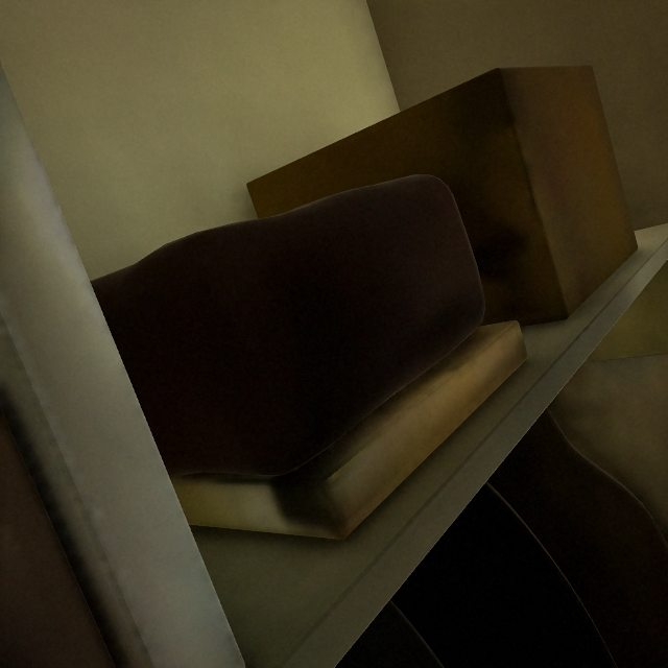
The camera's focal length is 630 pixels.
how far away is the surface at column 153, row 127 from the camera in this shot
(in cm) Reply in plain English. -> The camera sees the surface at column 153, row 127 at a depth of 54.2cm.
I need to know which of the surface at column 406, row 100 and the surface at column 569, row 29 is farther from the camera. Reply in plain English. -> Of the surface at column 406, row 100 and the surface at column 569, row 29, the one with the larger depth is the surface at column 406, row 100.
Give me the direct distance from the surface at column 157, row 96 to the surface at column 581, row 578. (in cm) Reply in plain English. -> Measured in 3D, the distance from the surface at column 157, row 96 to the surface at column 581, row 578 is 69.5cm.
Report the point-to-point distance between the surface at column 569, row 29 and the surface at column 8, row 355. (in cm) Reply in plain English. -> The straight-line distance between the surface at column 569, row 29 and the surface at column 8, row 355 is 72.8cm.
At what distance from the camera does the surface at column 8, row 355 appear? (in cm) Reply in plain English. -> The range from the camera to the surface at column 8, row 355 is 15.0cm.
